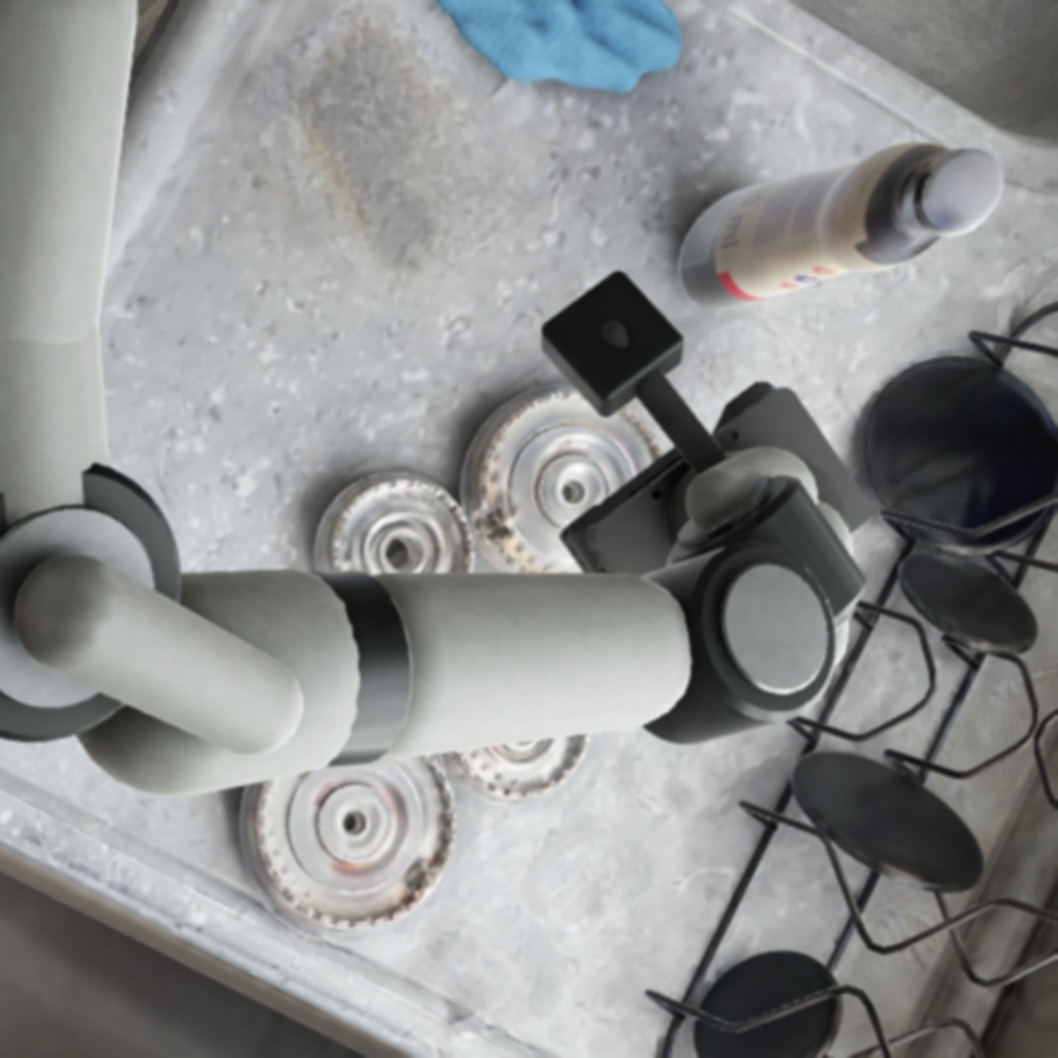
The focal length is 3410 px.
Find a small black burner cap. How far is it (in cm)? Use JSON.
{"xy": [989, 614], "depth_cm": 154.6}
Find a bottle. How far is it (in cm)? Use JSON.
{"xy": [785, 213], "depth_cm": 144.7}
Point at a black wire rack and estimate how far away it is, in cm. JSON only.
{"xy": [932, 759], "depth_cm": 157.1}
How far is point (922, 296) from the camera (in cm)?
158.3
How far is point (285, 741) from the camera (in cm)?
105.9
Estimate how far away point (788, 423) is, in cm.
135.9
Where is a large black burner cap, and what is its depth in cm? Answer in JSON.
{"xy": [866, 794], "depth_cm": 153.0}
